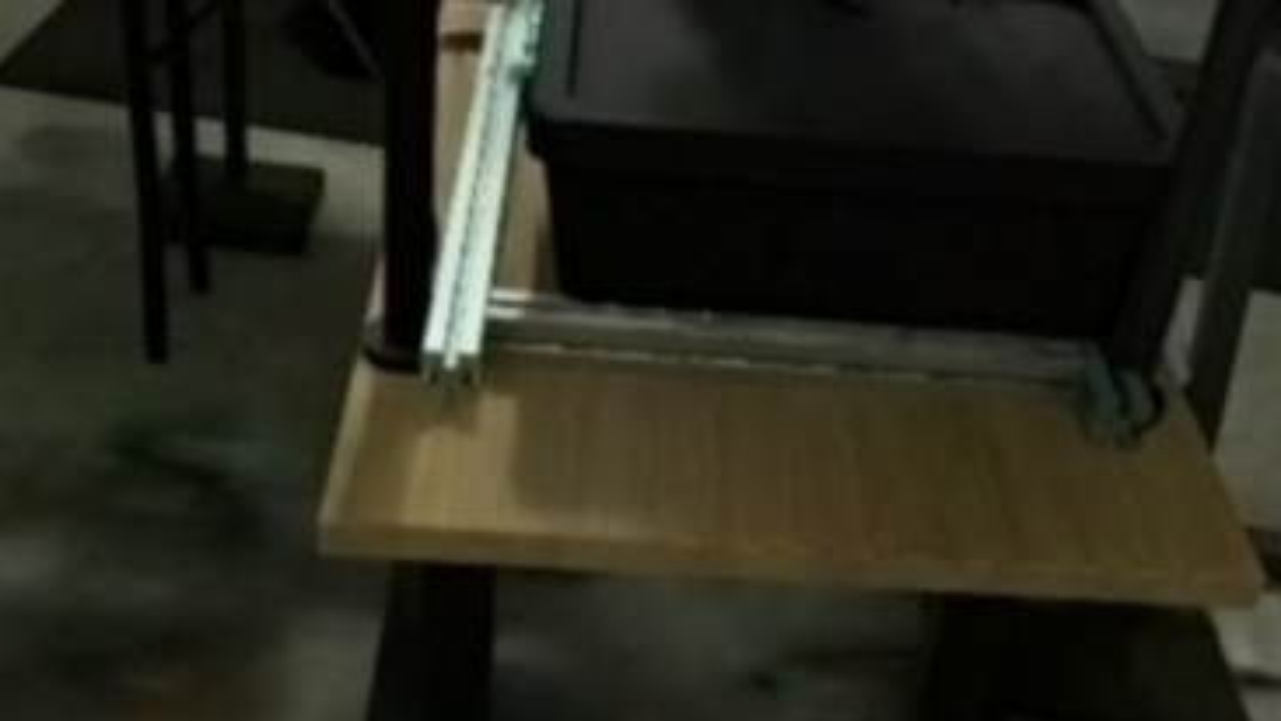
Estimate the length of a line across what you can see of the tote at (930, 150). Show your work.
Actual size ≈ 43.2 cm
Edges: (525, 117), (1168, 170)
Apparent size = √((1168 - 525)² + (170 - 117)²) = 645 px
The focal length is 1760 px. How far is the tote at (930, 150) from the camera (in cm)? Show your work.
Depth = focal length · actual size / apparent size = 1760 · 43.2 / 645 = 117.9 cm
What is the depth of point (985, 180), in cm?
118.4
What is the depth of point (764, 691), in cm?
210.5
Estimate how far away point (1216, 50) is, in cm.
112.6
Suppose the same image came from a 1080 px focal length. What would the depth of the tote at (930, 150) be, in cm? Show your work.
Depth = focal length · actual size / apparent size = 1080 · 43.2 / 645 = 72.3 cm
